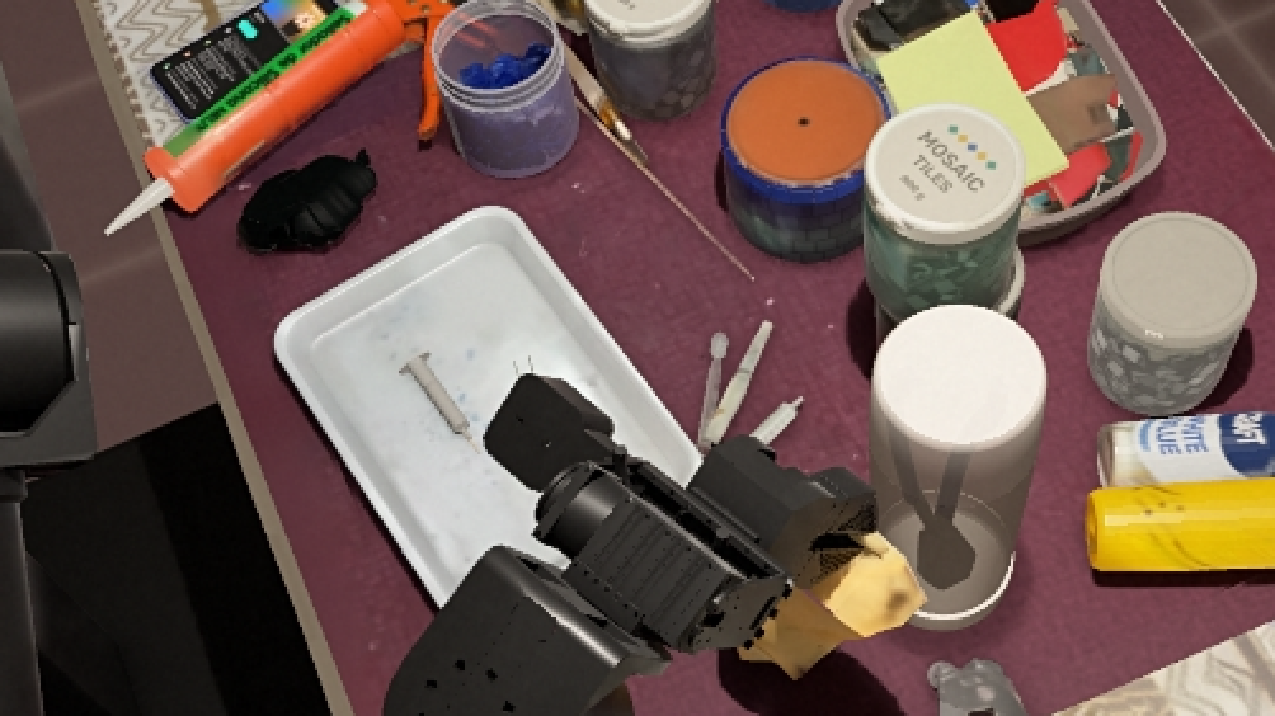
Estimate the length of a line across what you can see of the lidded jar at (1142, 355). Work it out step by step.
Real size ≈ 9.4 cm
Edge pixels: (1087, 343), (1221, 374)
Size in the image = √((1221 - 1087)² + (374 - 343)²) = 138 px
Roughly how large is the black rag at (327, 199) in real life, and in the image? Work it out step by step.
Real size ≈ 11.7 cm
Edge pixels: (238, 233), (378, 180)
Size in the image = √((378 - 238)² + (233 - 180)²) = 150 px
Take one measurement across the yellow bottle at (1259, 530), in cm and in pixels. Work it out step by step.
Real size ≈ 6.1 cm
Edge pixels: (1257, 477), (1262, 568)
Size in the image = √((1262 - 1257)² + (568 - 477)²) = 91 px
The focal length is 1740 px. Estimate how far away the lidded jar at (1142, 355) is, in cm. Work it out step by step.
Distance from the camera = focal length × real size / size in the image = 1740 × 9.4 / 138 = 118.5 cm
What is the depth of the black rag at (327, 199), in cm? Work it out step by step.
Distance from the camera = focal length × real size / size in the image = 1740 × 11.7 / 150 = 135.7 cm
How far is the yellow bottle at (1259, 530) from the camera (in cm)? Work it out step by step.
Distance from the camera = focal length × real size / size in the image = 1740 × 6.1 / 91 = 116.6 cm
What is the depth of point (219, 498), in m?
1.78
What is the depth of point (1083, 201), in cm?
129.1
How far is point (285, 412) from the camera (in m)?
1.31
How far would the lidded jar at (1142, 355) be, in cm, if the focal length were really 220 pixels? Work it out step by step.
Distance from the camera = focal length × real size / size in the image = 220 × 9.4 / 138 = 15.0 cm
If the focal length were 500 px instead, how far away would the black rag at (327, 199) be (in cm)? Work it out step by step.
Distance from the camera = focal length × real size / size in the image = 500 × 11.7 / 150 = 39.0 cm
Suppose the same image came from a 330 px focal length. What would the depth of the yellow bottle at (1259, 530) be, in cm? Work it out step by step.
Distance from the camera = focal length × real size / size in the image = 330 × 6.1 / 91 = 22.1 cm
